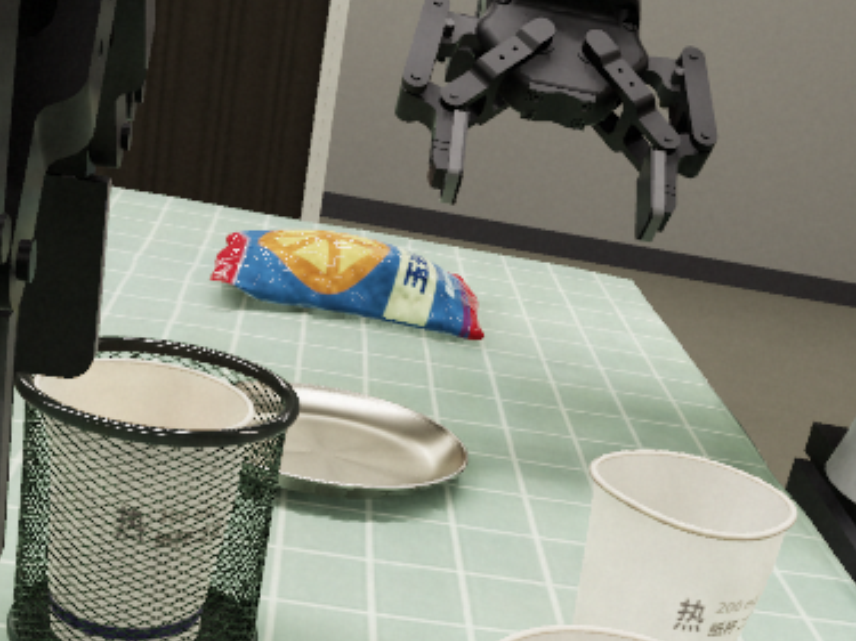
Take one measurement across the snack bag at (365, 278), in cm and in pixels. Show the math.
Real size ≈ 17.3 cm
Endpoints: (219, 251), (477, 299)
Size in the image = √((477 − 219)² + (299 − 251)²) = 262 px
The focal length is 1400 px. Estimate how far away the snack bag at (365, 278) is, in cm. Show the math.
Distance from the camera = focal length × real size / size in the image = 1400 × 17.3 / 262 = 92.4 cm
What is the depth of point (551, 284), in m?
1.101
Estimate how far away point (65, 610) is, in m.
0.471
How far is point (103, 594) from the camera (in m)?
0.461
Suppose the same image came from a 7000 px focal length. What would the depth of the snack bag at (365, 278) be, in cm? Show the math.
Distance from the camera = focal length × real size / size in the image = 7000 × 17.3 / 262 = 462.2 cm
